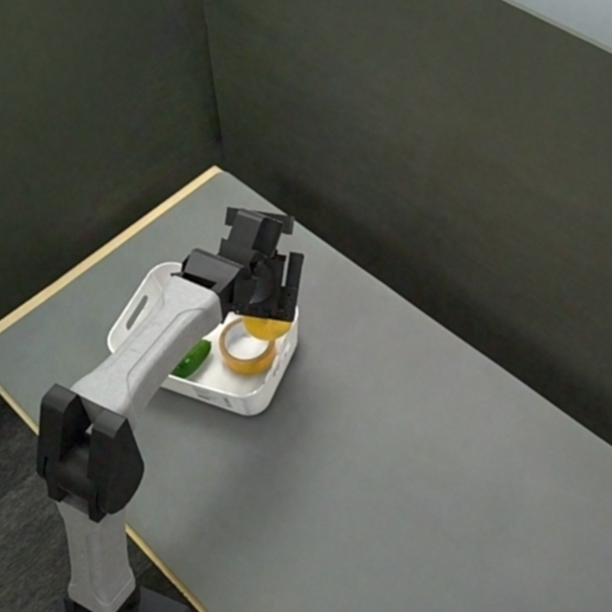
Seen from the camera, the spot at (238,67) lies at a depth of 5.4 ft.
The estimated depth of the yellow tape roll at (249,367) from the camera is 4.0 ft.
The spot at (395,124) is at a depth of 4.4 ft.
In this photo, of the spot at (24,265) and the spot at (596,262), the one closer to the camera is the spot at (596,262).
